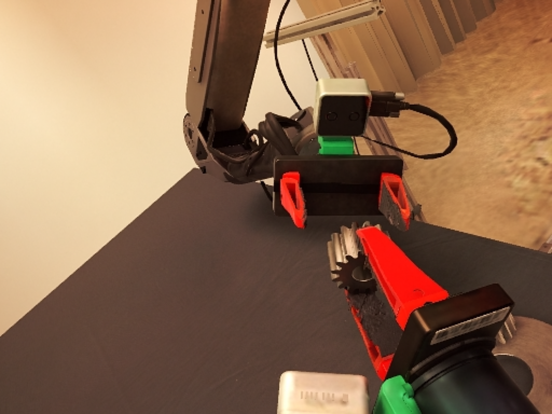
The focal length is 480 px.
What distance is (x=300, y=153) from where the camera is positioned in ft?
1.536

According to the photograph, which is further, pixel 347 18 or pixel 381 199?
pixel 347 18

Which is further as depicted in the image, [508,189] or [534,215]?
[508,189]

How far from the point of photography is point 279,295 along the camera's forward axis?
69.6cm

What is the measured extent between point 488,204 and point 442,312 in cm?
189.6

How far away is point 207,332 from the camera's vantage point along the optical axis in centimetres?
72.3

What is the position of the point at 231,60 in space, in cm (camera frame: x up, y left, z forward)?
(20.3, 6.2, 67.0)

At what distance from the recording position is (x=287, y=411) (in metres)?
0.213

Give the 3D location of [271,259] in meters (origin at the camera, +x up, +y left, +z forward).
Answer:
(-0.085, 0.008, 0.783)

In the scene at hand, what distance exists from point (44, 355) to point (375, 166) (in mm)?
846

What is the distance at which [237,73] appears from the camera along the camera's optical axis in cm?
69.2

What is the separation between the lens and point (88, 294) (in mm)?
1073

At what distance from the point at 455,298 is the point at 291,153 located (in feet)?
0.828

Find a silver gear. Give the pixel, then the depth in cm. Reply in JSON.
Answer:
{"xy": [347, 262], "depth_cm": 29.7}

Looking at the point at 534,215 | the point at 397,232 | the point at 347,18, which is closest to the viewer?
the point at 397,232

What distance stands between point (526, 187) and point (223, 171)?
1.592 m

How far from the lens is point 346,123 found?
1.279 ft

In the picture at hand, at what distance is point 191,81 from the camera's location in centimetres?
72.6
